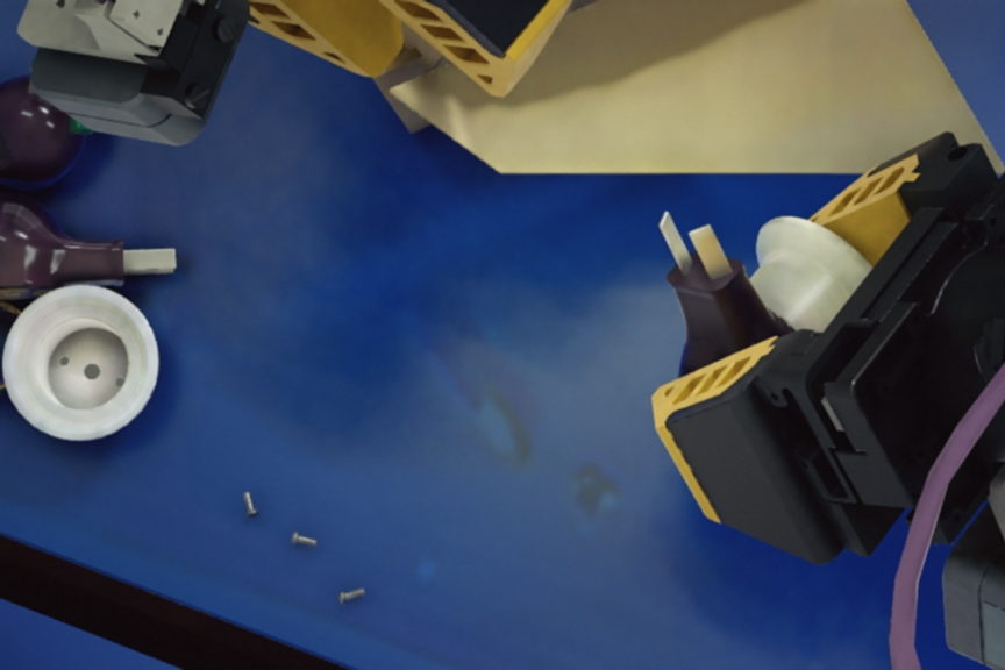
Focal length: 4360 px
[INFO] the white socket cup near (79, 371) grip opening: 0.05 meters
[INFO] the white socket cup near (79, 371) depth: 1.39 meters
